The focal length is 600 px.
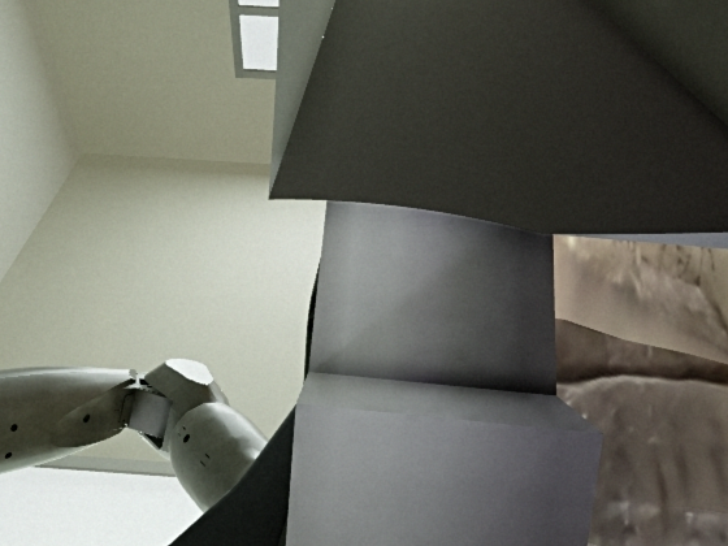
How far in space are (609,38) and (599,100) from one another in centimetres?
1.0

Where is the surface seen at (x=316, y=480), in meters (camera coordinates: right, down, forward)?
(-0.003, 0.012, 0.035)

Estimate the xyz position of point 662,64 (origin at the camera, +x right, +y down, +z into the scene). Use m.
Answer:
(0.015, -0.010, 0.030)

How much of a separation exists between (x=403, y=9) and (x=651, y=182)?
2.1 centimetres

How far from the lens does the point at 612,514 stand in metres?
1.084

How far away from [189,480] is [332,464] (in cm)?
68.5

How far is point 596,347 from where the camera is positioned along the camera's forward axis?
4.243 feet

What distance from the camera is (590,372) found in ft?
4.105

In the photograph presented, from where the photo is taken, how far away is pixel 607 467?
1141 mm

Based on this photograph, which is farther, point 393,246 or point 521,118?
point 393,246

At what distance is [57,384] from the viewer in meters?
0.689

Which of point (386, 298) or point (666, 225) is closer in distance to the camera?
point (666, 225)

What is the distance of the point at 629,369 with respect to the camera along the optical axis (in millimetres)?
1280

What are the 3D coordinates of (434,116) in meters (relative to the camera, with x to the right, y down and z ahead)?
(0.003, -0.006, 0.023)

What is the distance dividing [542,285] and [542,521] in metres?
0.016

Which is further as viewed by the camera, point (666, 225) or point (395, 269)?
point (395, 269)

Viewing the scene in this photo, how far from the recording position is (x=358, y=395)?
0.037 metres

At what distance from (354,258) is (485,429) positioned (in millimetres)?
16

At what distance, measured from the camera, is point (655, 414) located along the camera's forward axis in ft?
3.968

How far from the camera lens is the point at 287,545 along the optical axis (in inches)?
1.42
